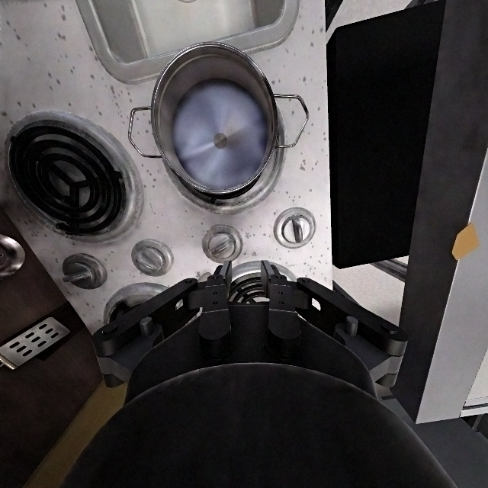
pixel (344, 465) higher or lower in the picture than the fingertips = lower
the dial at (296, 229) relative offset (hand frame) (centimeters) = 5.8 right, then 4.0 up, then 2.9 forward
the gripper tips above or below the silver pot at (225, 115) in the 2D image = below
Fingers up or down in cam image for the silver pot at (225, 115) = up
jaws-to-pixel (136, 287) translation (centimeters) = 15.0 left, then 4.3 down, then 4.1 forward
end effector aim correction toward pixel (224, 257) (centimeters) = 2.7 left, then 0.2 up
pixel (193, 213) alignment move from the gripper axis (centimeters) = 6.5 left, then 5.6 up
